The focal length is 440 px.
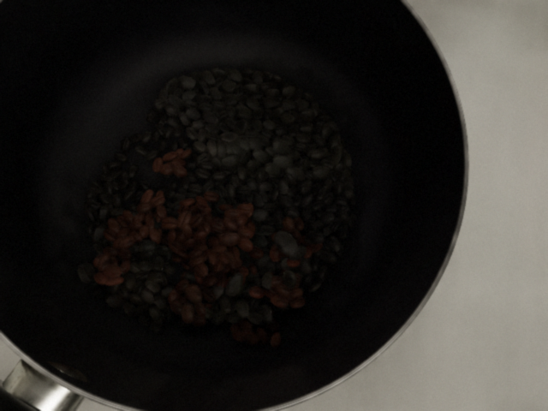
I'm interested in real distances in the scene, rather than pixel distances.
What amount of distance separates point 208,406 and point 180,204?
133 mm

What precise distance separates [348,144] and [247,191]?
81 mm

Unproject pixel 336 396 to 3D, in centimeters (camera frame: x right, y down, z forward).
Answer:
(4.0, 12.3, 28.3)

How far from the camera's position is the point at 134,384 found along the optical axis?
0.206 m

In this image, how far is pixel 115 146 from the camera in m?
0.303

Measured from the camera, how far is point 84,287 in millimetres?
273

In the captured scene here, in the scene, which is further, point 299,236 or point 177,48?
point 177,48

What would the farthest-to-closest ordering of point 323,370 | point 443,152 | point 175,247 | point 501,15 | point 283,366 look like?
point 501,15, point 175,247, point 283,366, point 443,152, point 323,370

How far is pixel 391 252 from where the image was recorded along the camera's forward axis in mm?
273

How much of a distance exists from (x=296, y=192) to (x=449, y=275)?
121 millimetres

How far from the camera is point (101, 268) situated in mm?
271

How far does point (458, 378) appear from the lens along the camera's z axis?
0.290 m

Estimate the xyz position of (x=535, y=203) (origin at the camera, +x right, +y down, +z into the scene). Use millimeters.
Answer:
(191, -2, 318)

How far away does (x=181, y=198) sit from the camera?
29.5 cm

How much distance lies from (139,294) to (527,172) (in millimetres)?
288

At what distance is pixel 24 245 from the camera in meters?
0.249

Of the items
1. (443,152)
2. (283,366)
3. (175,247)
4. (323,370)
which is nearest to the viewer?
(323,370)

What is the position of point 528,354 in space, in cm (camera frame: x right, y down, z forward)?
(17.3, 10.1, 29.6)

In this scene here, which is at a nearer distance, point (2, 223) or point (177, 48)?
point (2, 223)

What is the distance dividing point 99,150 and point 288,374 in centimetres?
19.5

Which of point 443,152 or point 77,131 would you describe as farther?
point 77,131

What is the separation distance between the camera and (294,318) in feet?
0.933

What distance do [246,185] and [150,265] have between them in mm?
82
